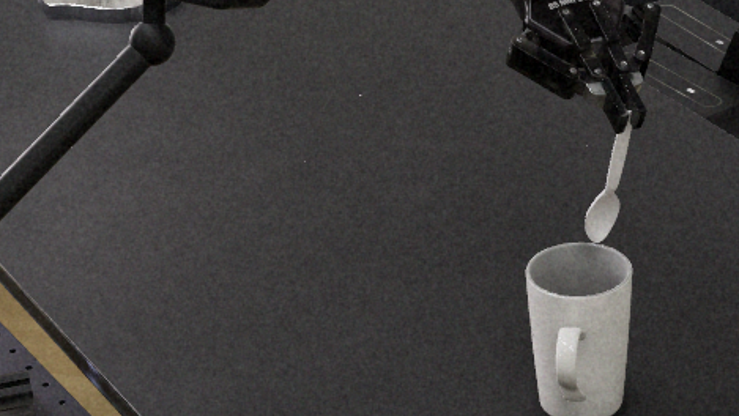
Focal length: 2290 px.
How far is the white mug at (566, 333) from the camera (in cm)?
184.1
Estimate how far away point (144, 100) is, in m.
2.397
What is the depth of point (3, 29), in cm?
256.3
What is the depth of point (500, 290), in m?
2.043
